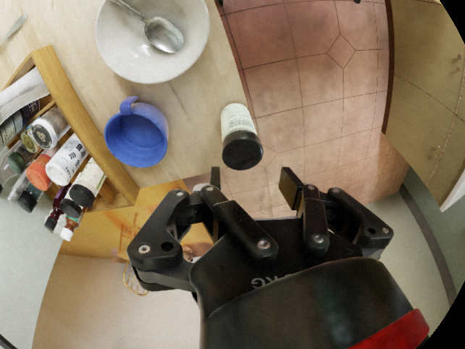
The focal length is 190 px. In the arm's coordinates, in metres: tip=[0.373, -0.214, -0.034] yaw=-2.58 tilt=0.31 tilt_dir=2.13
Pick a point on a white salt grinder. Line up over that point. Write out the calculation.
White salt grinder: at (15, 101)
Going straight down, the gripper lands at: (241, 139)
Gap right in the picture ~ -0.330 m
Gap up in the picture ~ 0.075 m
Picture right, in the arm's axes = (cos(yaw), sin(yaw)) = (cos(-2.58), sin(-2.58)) = (-0.846, -0.533)
Picture up, in the arm's axes = (-sin(yaw), cos(yaw)) = (0.533, -0.846)
Move = gap right * picture right + gap up * picture up = -0.330 * (-0.846, -0.533) + 0.075 * (0.533, -0.846) = (0.319, 0.112) m
Target = tip + move = (0.373, -0.214) + (0.319, 0.112) = (0.692, -0.102) m
Length of the move = sqrt(0.319**2 + 0.112**2) = 0.338 m
Lined up already (within 0.02 m)? 0.338 >= 0.02, so no
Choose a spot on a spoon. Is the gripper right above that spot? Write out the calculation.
Spoon: at (157, 26)
Going straight down, the gripper lands at: (241, 139)
Gap right in the picture ~ -0.103 m
Gap up in the picture ~ 0.123 m
Picture right, in the arm's axes = (cos(yaw), sin(yaw)) = (cos(-2.58), sin(-2.58)) = (-0.846, -0.533)
Picture up, in the arm's axes = (-sin(yaw), cos(yaw)) = (0.533, -0.846)
Move = gap right * picture right + gap up * picture up = -0.103 * (-0.846, -0.533) + 0.123 * (0.533, -0.846) = (0.153, -0.049) m
Target = tip + move = (0.373, -0.214) + (0.153, -0.049) = (0.526, -0.263) m
Length of the move = sqrt(0.153**2 + (-0.049)**2) = 0.161 m
Lined up (within 0.02 m)? 0.161 >= 0.02, so no
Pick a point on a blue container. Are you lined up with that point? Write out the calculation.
Blue container: at (149, 130)
Going straight down, the gripper lands at: (241, 139)
Gap right in the picture ~ -0.143 m
Gap up in the picture ~ -0.049 m (measured parallel to the ground, though from here the point appears above the landing spot)
Picture right, in the arm's axes = (cos(yaw), sin(yaw)) = (cos(-2.58), sin(-2.58)) = (-0.846, -0.533)
Picture up, in the arm's axes = (-sin(yaw), cos(yaw)) = (0.533, -0.846)
Move = gap right * picture right + gap up * picture up = -0.143 * (-0.846, -0.533) + (-0.049) * (0.533, -0.846) = (0.095, 0.118) m
Target = tip + move = (0.373, -0.214) + (0.095, 0.118) = (0.468, -0.096) m
Length of the move = sqrt(0.095**2 + 0.118**2) = 0.151 m
Lined up (within 0.02 m)? 0.151 >= 0.02, so no
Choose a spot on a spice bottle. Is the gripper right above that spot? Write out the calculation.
Spice bottle: at (91, 173)
Going straight down, the gripper lands at: (241, 139)
Gap right in the picture ~ -0.251 m
Gap up in the picture ~ -0.093 m
Picture right, in the arm's axes = (cos(yaw), sin(yaw)) = (cos(-2.58), sin(-2.58)) = (-0.846, -0.533)
Picture up, in the arm's axes = (-sin(yaw), cos(yaw)) = (0.533, -0.846)
Move = gap right * picture right + gap up * picture up = -0.251 * (-0.846, -0.533) + (-0.093) * (0.533, -0.846) = (0.163, 0.212) m
Target = tip + move = (0.373, -0.214) + (0.163, 0.212) = (0.536, -0.002) m
Length of the move = sqrt(0.163**2 + 0.212**2) = 0.267 m
Lined up (within 0.02 m)? 0.267 >= 0.02, so no
